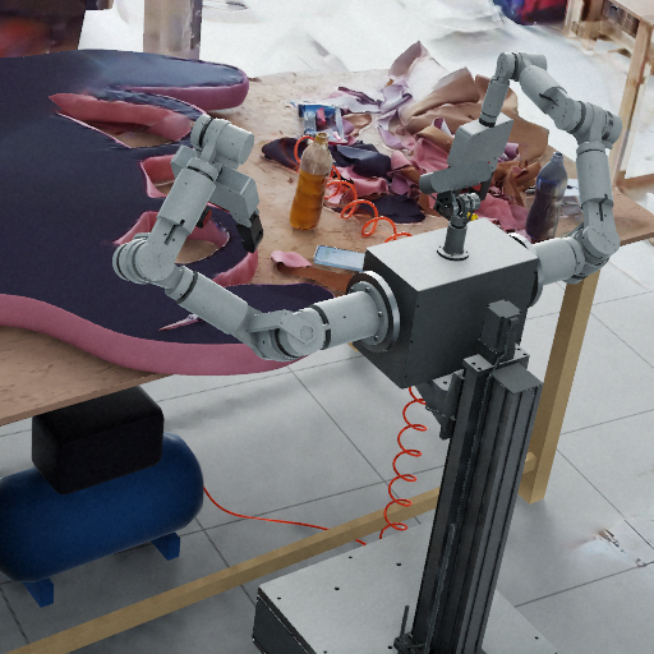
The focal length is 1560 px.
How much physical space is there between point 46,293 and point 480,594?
116.5 centimetres

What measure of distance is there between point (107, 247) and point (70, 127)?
61.7cm

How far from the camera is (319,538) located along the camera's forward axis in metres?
4.25

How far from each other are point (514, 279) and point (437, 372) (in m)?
0.25

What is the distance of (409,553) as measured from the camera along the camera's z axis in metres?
3.89

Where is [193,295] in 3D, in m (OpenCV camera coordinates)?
(-0.256, -0.060, 2.988)

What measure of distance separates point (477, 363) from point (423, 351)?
0.373ft

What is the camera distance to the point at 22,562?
4.01 m

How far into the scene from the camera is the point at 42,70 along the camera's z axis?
4.40 m

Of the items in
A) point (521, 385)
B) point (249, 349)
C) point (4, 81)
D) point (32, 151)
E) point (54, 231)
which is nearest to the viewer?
point (521, 385)

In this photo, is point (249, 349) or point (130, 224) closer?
point (249, 349)

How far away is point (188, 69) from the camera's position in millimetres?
4515

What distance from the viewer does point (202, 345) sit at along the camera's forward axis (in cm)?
336.5

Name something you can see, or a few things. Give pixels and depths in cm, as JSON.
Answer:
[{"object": "clear plastic bottle", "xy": [309, 217], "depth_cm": 395.8}, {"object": "dark slate-blue scrap", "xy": [369, 161], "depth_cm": 421.6}]

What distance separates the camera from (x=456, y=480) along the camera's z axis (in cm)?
327.8

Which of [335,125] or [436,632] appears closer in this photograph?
[436,632]

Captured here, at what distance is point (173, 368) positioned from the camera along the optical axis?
3.39 meters

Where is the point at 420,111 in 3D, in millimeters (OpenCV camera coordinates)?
(270, -619, 4492)
